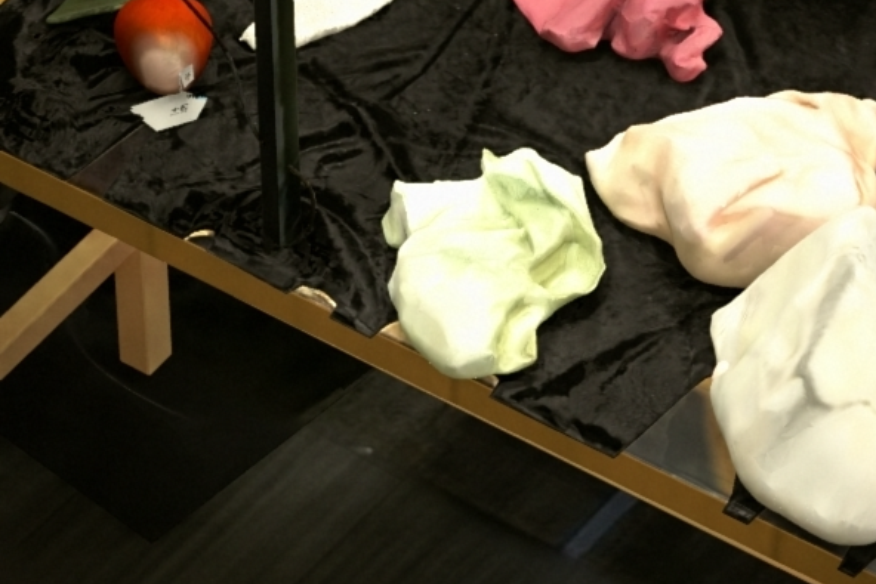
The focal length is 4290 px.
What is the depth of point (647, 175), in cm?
335.4
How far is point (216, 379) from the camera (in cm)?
446.1
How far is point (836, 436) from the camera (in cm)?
313.6
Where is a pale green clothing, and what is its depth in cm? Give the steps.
Location: (469, 281)
Endpoints: (390, 296), (594, 229)
Size in the image = sqrt((594 - 390)^2 + (296 - 229)^2) = 215 px
True size ≈ 16.7 cm
Distance from the camera = focal length * true size / size in the image = 4290 * 16.7 / 215 = 333.2 cm
